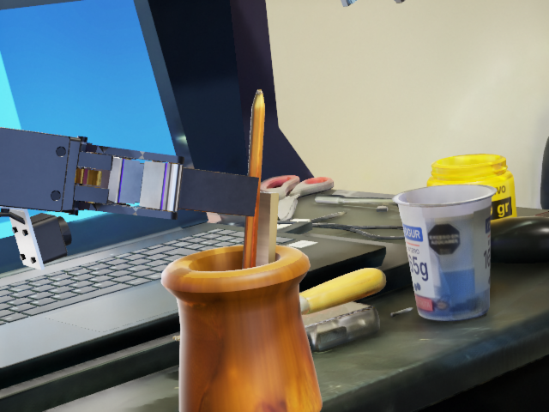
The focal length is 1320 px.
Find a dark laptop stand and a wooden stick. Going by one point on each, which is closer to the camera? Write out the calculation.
Dark laptop stand: pixel (103, 376), depth ≈ 88.2 cm
Wooden stick: pixel (268, 240), depth ≈ 79.7 cm
Comparison: 79.7 < 88.2
Answer: wooden stick
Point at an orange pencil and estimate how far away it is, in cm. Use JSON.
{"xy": [250, 241], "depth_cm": 80.4}
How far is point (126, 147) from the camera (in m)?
1.197
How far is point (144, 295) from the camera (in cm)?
98.6
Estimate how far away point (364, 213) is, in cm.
139.2
